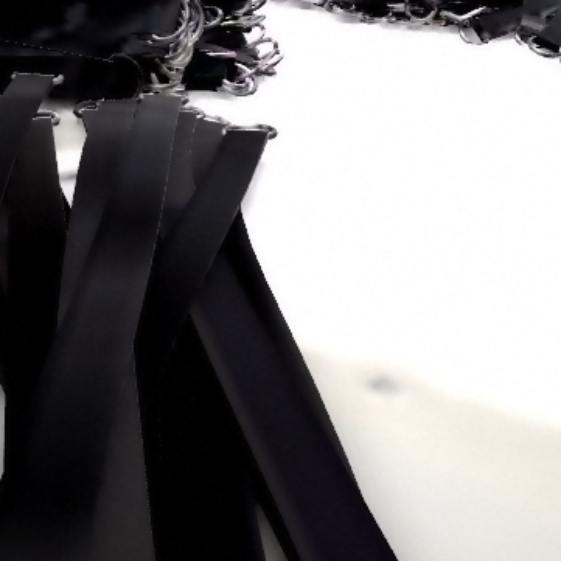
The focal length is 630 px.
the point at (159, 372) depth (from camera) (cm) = 13.4
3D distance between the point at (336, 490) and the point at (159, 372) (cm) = 4.5
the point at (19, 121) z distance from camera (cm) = 24.9
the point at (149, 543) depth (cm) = 9.5
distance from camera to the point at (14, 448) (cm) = 10.7
